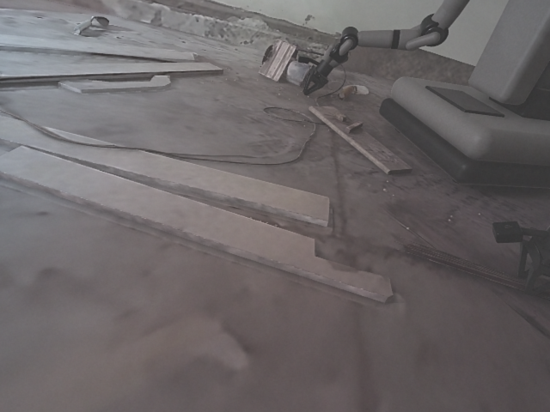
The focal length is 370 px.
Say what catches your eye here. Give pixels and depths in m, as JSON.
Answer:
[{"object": "long dark grooved strip", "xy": [453, 260], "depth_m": 0.736}, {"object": "long pale beige strip", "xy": [59, 178], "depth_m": 0.689}]

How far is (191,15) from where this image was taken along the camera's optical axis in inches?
74.14

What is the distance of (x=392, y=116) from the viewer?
1249 mm

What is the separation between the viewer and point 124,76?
1188 mm

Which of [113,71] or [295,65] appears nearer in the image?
[113,71]

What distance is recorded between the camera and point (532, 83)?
1.03m

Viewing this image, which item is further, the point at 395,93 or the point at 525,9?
the point at 395,93

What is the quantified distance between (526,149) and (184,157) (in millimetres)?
884

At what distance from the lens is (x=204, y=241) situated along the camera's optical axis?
2.103ft

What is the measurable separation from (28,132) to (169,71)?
61.3 centimetres

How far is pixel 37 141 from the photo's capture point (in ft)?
2.55

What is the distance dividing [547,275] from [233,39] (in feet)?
5.82

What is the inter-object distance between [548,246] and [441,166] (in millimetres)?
424

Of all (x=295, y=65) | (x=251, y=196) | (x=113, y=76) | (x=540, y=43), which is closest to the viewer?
(x=251, y=196)

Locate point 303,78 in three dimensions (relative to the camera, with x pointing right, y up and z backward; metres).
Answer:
(0.119, 0.528, -1.515)

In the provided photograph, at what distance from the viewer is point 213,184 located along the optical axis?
2.553 ft

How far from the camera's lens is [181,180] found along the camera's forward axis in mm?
767

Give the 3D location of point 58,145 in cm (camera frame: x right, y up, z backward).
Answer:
(-46.0, 12.9, -78.0)
